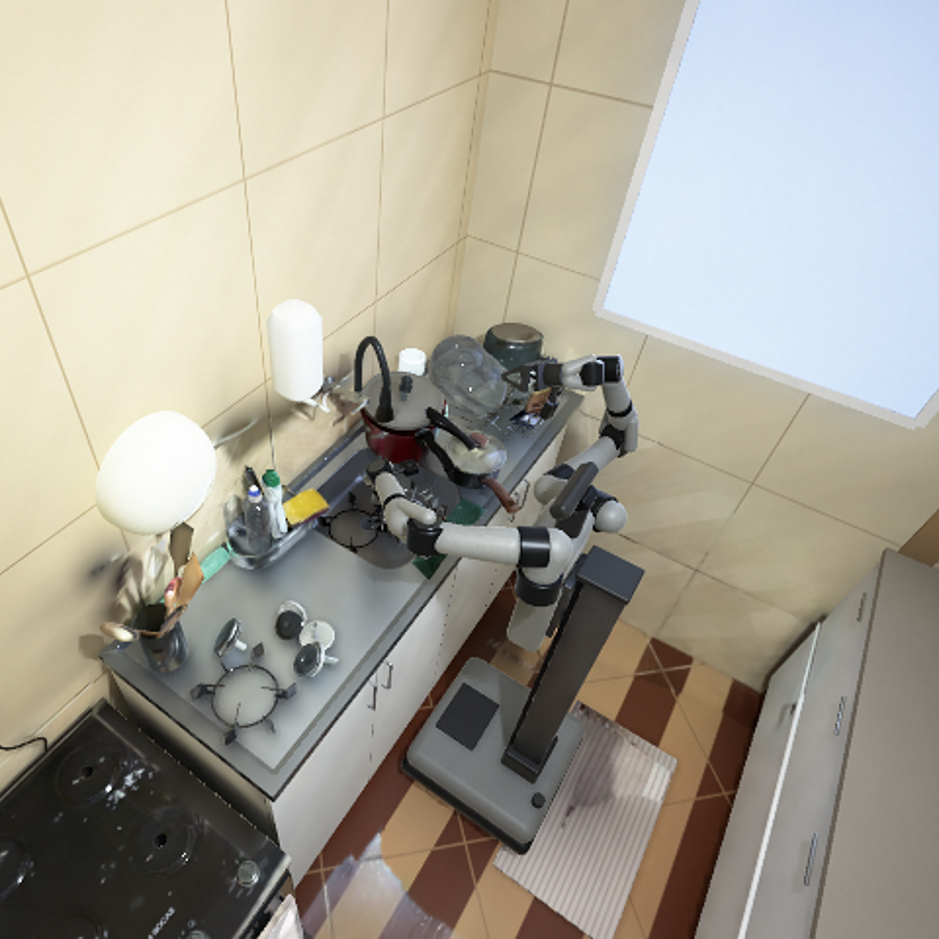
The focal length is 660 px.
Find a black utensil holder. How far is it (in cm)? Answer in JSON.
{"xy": [177, 652], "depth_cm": 150.8}
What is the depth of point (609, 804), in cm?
233.2
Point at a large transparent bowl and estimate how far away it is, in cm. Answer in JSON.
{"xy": [486, 402], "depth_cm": 204.0}
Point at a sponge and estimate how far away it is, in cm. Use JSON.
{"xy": [308, 509], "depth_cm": 179.2}
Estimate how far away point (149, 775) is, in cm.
151.8
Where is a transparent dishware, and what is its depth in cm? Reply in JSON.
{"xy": [466, 370], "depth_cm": 196.6}
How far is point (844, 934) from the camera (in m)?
1.30
